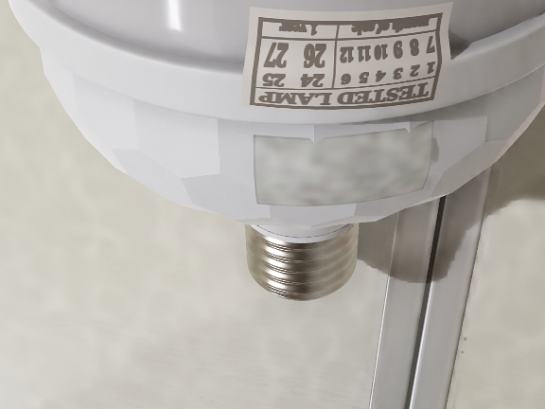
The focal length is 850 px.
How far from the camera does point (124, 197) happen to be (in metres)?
0.237

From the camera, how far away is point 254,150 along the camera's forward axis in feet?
0.386

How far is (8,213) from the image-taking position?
249 millimetres

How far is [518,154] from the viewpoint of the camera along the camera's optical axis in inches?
8.02

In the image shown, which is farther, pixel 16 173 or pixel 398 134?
pixel 16 173

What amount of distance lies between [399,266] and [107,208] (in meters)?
0.083

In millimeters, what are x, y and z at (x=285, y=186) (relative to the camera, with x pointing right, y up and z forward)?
(2, 3, 121)

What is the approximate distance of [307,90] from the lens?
0.349 feet

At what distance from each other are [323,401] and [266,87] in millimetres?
164

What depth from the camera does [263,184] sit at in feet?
0.399

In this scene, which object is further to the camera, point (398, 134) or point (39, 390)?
point (39, 390)

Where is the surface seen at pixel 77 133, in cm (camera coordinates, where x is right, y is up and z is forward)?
(-5.3, 1.9, 23.2)

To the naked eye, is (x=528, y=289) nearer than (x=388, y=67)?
No

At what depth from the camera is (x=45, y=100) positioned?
229 mm

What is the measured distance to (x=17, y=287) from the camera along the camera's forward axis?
26.0cm

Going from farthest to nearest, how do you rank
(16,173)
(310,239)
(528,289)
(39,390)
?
(39,390), (16,173), (528,289), (310,239)

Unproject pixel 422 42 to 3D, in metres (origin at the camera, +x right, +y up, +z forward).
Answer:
(0.019, 0.020, 0.106)

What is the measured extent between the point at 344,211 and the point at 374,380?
12.6 centimetres

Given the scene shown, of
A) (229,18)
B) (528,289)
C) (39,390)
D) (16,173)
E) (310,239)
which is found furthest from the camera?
(39,390)

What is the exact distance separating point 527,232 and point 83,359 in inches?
5.57

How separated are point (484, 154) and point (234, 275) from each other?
121mm

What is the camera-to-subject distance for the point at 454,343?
231mm

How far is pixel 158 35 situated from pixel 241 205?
32 millimetres
